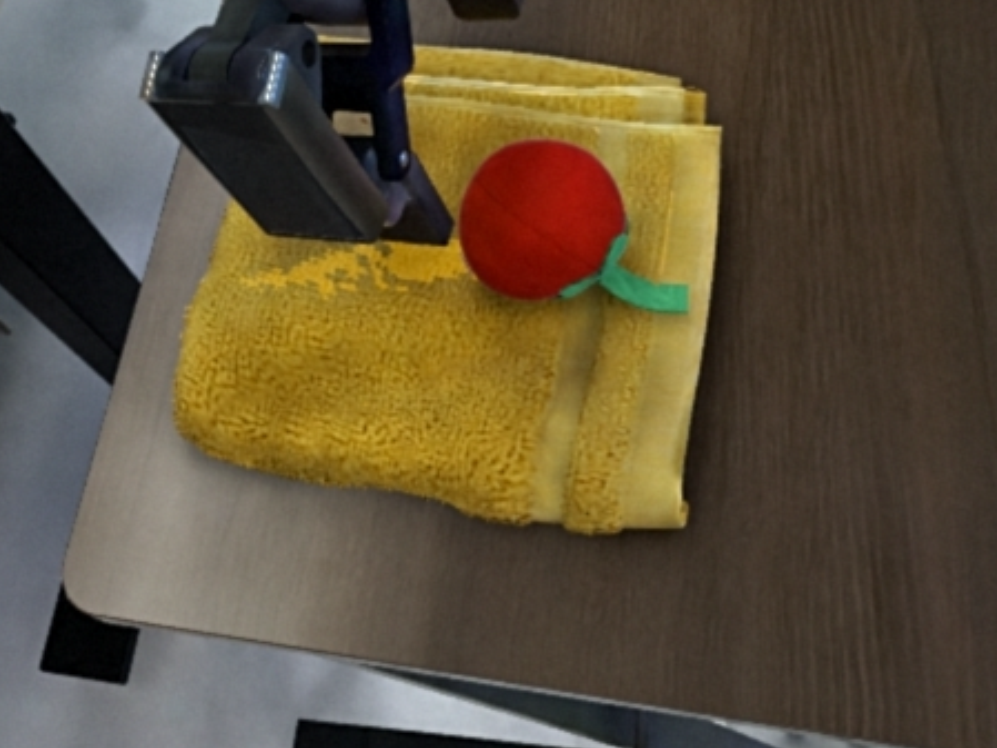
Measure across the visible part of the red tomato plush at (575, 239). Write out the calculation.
Real size ≈ 4.7 cm
Endpoints: (570, 297), (583, 148)
Size in pixels = √((583 - 570)² + (297 - 148)²) = 150 px
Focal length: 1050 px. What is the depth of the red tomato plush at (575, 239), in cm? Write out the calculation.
Depth = focal length × real size / size in pixels = 1050 × 4.7 / 150 = 32.9 cm
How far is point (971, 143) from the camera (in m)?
0.389
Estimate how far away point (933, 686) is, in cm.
30.9
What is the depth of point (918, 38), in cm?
41.4
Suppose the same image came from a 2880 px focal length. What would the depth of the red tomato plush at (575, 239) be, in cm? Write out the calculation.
Depth = focal length × real size / size in pixels = 2880 × 4.7 / 150 = 90.2 cm
